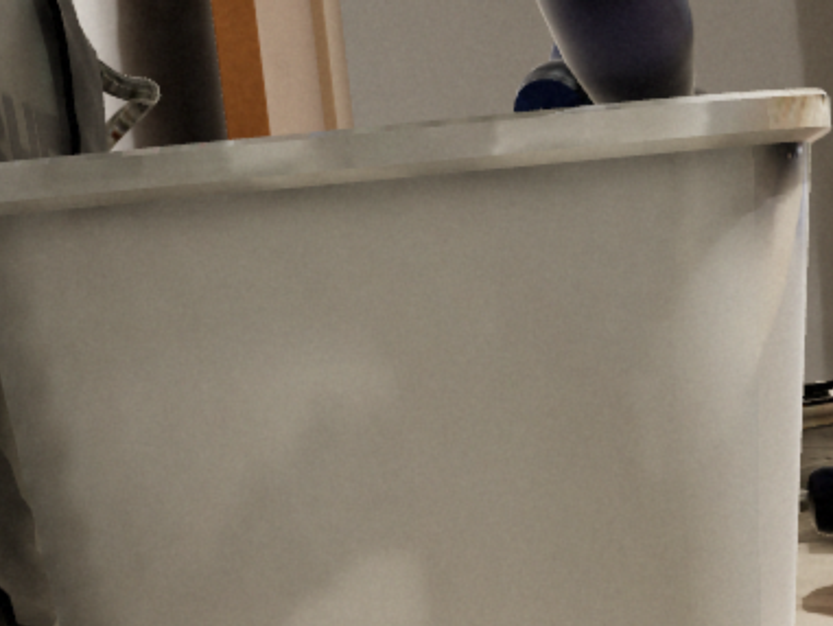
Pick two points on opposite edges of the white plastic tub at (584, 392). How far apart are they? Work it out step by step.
True size ≈ 12.6 cm
Edges: (33, 510), (799, 438)
Size in the image = sqrt((799 - 33)^2 + (510 - 438)^2) = 769 px
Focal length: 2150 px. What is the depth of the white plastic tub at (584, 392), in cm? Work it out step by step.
Depth = focal length * true size / size in the image = 2150 * 12.6 / 769 = 35.2 cm
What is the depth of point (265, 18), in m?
1.781
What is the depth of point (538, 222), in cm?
33.1
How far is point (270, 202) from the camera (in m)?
0.332
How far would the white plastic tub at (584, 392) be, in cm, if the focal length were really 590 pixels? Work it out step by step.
Depth = focal length * true size / size in the image = 590 * 12.6 / 769 = 9.7 cm
